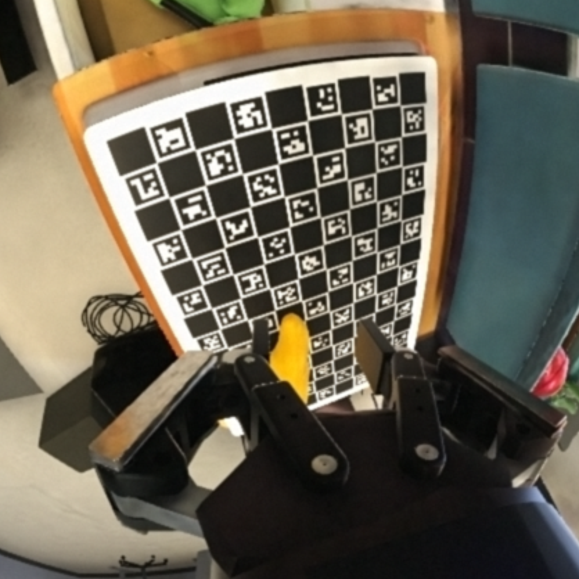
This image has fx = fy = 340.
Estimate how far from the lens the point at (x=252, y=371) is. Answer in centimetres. 11.2
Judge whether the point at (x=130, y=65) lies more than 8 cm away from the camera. Yep
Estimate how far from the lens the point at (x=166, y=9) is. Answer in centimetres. 18.8
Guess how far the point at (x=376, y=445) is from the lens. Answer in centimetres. 8.4
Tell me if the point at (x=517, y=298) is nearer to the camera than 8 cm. Nope
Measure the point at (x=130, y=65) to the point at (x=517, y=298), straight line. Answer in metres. 0.276
